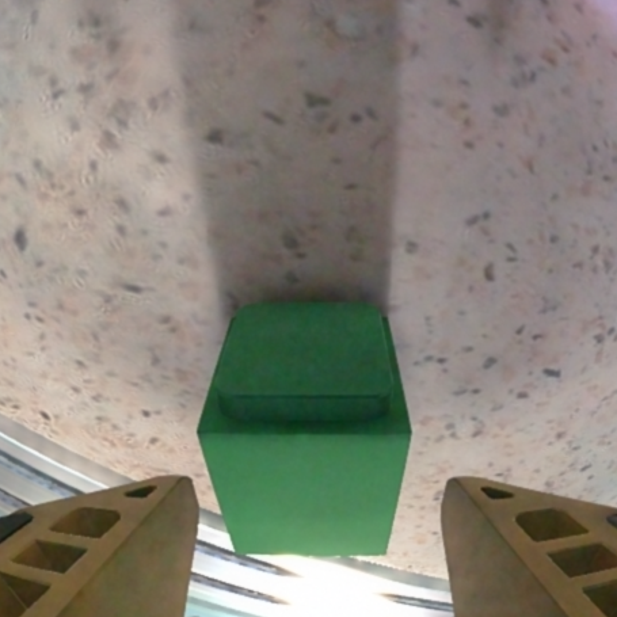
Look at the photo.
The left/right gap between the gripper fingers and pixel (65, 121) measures 5 cm left.
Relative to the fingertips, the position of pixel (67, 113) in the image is higher.
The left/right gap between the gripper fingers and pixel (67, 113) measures 5 cm left.
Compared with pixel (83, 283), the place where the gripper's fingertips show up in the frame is lower.
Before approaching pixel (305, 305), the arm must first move 0 cm left and 4 cm up.
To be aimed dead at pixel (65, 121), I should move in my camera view up.
